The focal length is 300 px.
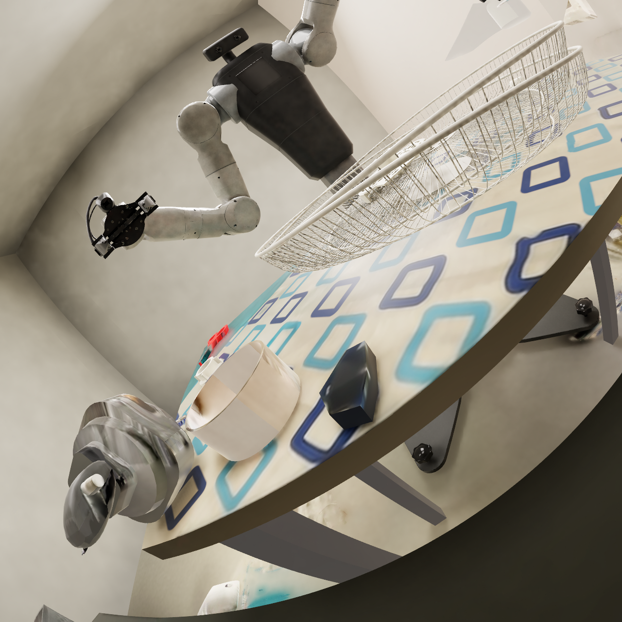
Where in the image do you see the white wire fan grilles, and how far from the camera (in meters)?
[487, 110], 0.104 meters

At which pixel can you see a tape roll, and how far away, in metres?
(242, 401), 0.162 metres

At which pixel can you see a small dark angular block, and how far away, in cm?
(353, 369), 14.7 cm

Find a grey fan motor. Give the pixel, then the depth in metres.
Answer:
(139, 480), 0.153 metres

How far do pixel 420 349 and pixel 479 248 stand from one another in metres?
0.08

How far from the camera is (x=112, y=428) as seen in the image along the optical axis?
0.16 m

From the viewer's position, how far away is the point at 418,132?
0.405 ft

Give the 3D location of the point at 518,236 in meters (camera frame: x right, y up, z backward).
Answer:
(0.119, 0.043, -0.143)

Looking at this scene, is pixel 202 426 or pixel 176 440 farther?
pixel 176 440

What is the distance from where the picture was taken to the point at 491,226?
171mm

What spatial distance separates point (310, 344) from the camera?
0.780 feet

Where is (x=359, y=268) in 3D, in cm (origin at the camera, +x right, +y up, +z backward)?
(4.7, 4.1, -28.7)

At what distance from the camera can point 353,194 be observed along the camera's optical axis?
150 millimetres

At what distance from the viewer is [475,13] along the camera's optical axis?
0.893ft

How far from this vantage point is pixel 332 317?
24.7cm

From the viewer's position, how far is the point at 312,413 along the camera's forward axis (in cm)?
16.6

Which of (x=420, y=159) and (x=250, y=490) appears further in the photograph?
(x=420, y=159)

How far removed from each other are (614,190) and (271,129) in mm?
744

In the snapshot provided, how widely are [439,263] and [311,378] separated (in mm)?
114

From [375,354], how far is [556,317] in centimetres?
101.1
